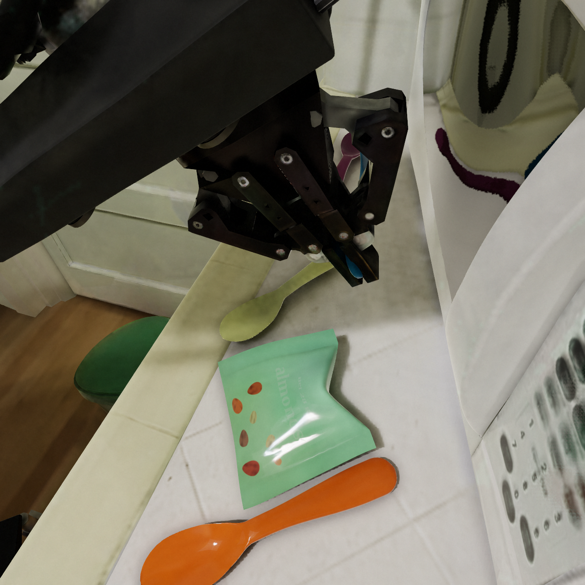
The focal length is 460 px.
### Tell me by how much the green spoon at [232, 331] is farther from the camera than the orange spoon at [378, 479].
8.0 centimetres

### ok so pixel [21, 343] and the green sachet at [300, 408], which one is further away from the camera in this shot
Pixel [21, 343]

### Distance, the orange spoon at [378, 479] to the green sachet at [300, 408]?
6.4 centimetres

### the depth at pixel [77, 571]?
25.8 centimetres

